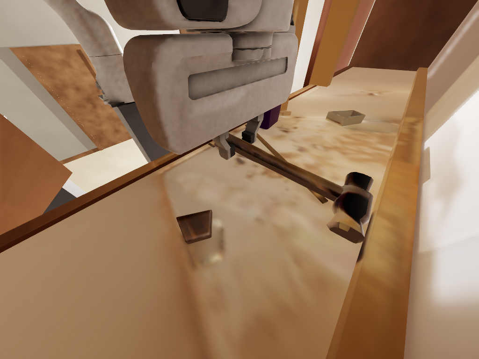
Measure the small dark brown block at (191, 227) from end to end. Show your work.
Real size ~ 3.9 cm
Edges: (181, 230), (211, 224)
Size in the image = sqrt((211 - 181)**2 + (230 - 224)**2) = 31 px
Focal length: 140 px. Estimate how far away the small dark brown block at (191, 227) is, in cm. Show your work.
Distance = focal length * real size / size in the image = 140 * 3.9 / 31 = 17.6 cm
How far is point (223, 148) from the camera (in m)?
0.179
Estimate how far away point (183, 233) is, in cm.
17.5
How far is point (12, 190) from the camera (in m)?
0.306
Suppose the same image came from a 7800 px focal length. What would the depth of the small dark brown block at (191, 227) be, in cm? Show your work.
Distance = focal length * real size / size in the image = 7800 * 3.9 / 31 = 981.3 cm
